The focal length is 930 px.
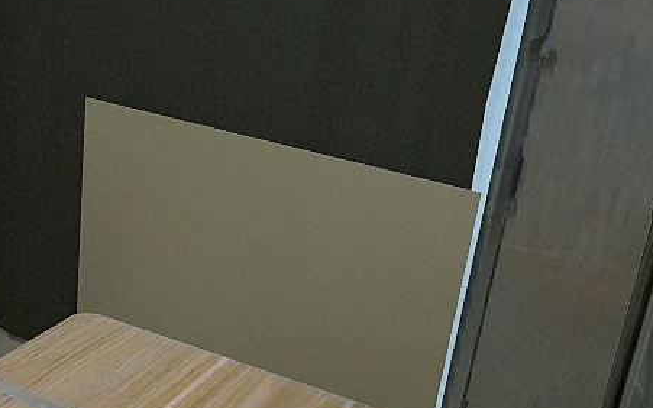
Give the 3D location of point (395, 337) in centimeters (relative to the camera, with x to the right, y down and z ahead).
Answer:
(17.6, 33.9, 234.0)

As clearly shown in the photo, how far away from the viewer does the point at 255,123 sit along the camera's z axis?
2368 mm

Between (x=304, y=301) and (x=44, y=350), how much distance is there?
1.317 m

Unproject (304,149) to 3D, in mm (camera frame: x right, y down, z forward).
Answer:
(-54, -133, 2304)

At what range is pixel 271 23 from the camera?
2.282 metres

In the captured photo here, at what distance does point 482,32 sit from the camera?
2.097 m

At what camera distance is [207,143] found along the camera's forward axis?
2387 millimetres

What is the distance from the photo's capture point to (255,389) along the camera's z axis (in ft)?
3.637

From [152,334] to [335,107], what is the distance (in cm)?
116.8

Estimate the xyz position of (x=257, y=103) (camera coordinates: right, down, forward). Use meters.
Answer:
(-0.175, -0.252, 2.352)

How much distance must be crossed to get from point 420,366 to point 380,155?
1.788 feet

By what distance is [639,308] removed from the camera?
1.105 m

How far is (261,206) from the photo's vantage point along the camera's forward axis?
2.379m

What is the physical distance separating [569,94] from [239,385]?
128.3 centimetres

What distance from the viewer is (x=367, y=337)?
7.774 feet

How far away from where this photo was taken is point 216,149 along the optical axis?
93.80 inches
